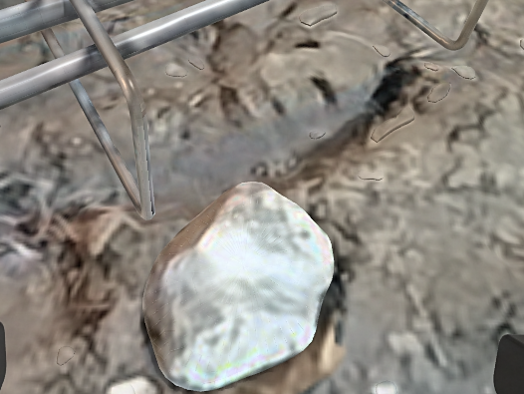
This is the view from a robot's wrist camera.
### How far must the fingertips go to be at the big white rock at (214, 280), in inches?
10.2 in

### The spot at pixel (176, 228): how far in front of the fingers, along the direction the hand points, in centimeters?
29.7 cm

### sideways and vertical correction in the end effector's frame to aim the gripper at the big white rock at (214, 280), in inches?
0.2 in to the left and 3.4 in down

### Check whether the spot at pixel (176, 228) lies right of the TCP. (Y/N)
N

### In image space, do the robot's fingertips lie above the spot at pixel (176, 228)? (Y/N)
N

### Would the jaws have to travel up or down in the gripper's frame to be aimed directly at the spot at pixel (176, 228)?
down

